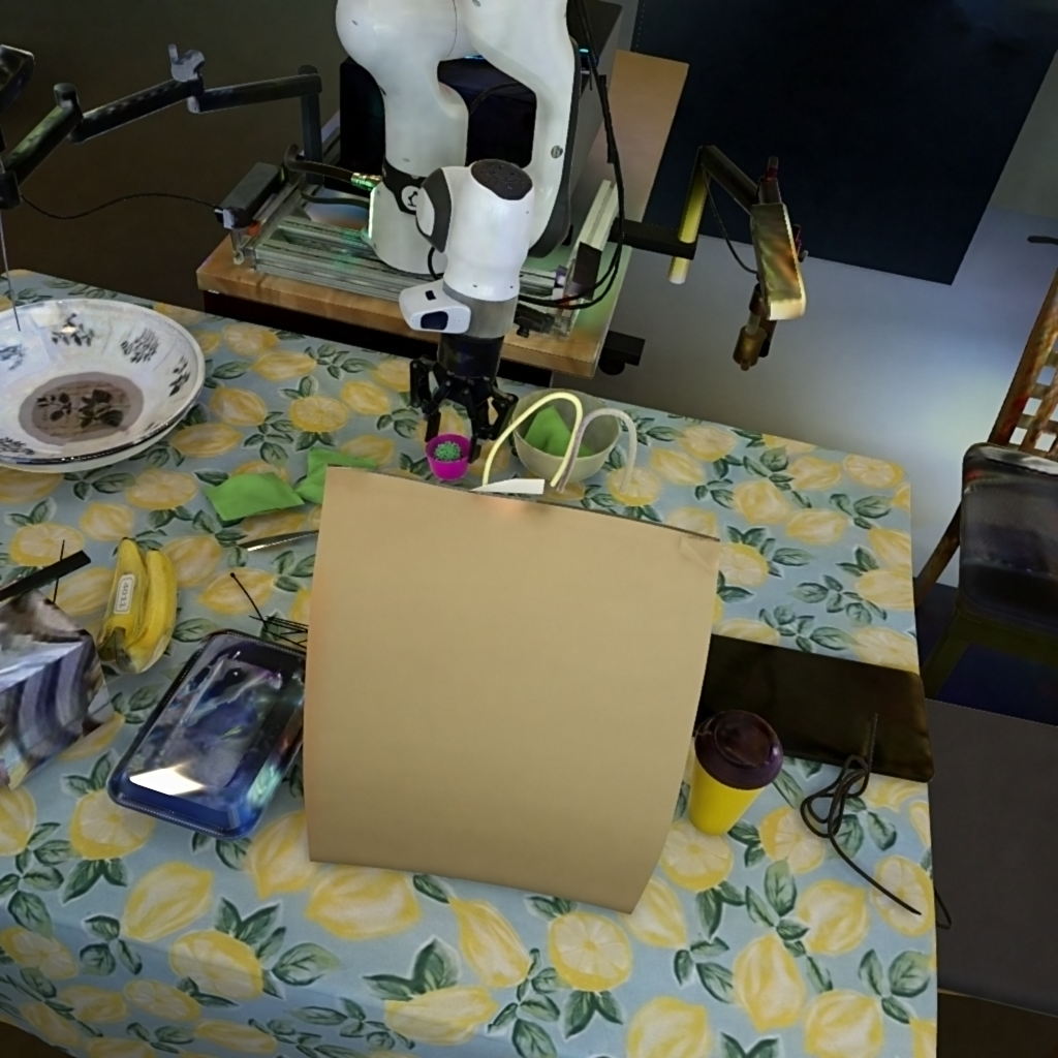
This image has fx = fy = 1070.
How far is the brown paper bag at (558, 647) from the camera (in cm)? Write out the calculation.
Real size: about 31.5 cm
Edges: (309, 612), (705, 668)
Size in pixels = sqrt((705 - 309)^2 + (668 - 612)^2) = 400 px
Depth = focal length * real size / size in pixels = 1070 * 31.5 / 400 = 84.3 cm
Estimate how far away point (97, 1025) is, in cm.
104.5
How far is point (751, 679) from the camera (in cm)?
120.0
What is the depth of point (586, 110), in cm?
176.0
